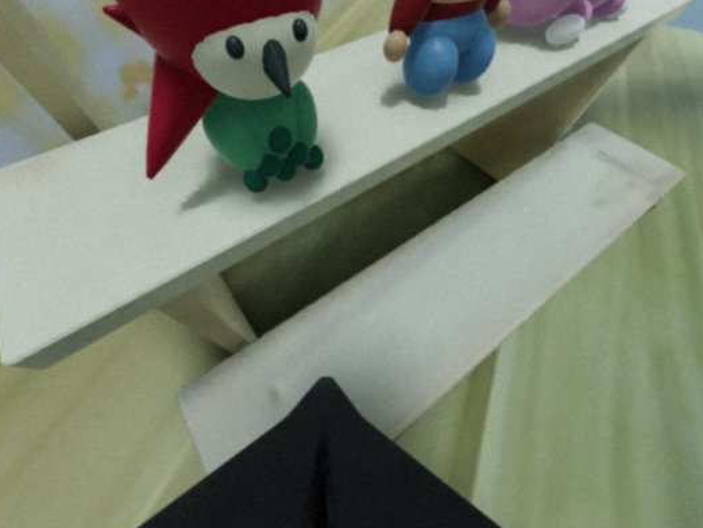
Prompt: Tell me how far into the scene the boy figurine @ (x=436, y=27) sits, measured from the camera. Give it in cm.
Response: Approx. 8.0 centimetres

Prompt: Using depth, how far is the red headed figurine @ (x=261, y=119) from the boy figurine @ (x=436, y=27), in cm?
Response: Approx. 6.0 centimetres

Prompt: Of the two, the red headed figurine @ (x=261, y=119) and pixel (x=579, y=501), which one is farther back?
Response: Pixel (x=579, y=501)

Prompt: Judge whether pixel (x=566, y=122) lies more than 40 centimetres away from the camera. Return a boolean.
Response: False

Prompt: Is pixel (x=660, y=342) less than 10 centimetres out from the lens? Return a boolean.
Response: False

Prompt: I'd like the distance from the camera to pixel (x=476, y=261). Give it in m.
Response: Approx. 0.133 metres

